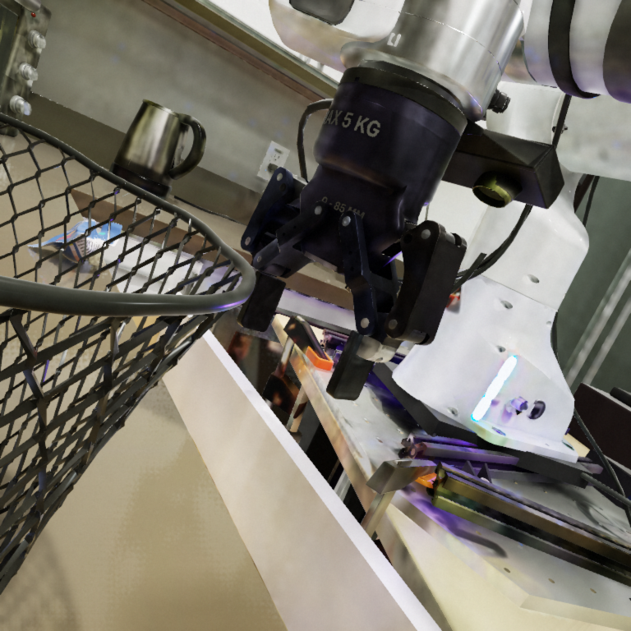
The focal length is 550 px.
The silver electric kettle near (x=164, y=129) — how wide is it in reality? Answer: 0.180 meters
I need to know which is nearer the camera, the black mesh bin near (x=158, y=303) or the silver electric kettle near (x=164, y=129). Answer: the black mesh bin
